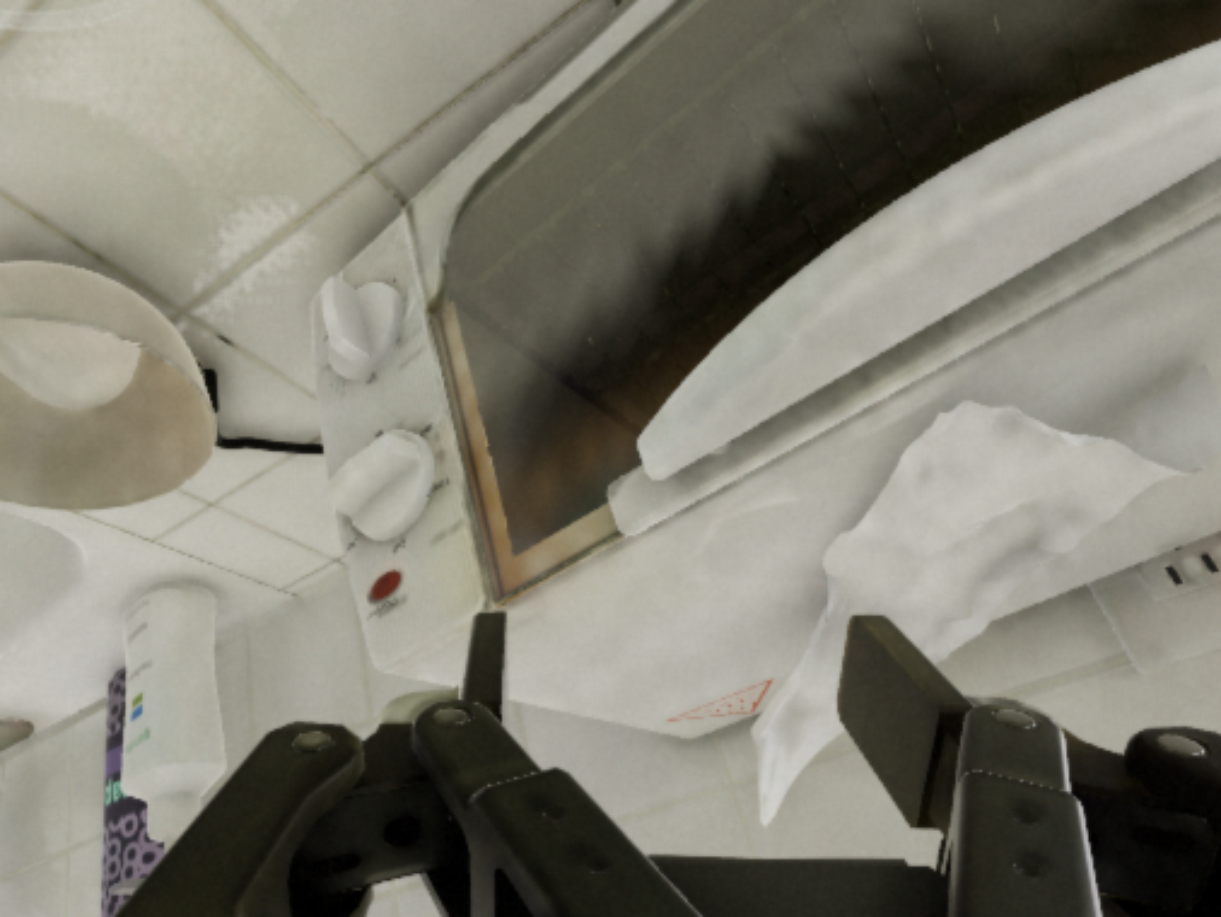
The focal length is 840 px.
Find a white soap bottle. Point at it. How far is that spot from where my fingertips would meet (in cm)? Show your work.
Where the fingertips would meet: at (669, 646), depth: about 16.7 cm
White soap bottle: at (184, 640), depth: about 57.2 cm
Ahead = object depth - fingertip depth = 57.2 - 16.7 = 40.5 cm
Right of the fingertips: about -25.4 cm
Down from the fingertips: about 3.2 cm
Straight-line distance = sqrt(ahead^2 + right^2 + down^2) = sqrt(40.5^2 + (-25.4)^2 + 3.2^2) = 47.9 cm
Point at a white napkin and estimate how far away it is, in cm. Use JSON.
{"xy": [966, 466], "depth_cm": 20.7}
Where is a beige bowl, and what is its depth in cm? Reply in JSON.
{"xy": [32, 360], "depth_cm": 38.7}
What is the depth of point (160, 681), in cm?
55.2
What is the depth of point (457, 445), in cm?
28.5
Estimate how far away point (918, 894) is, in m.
0.087
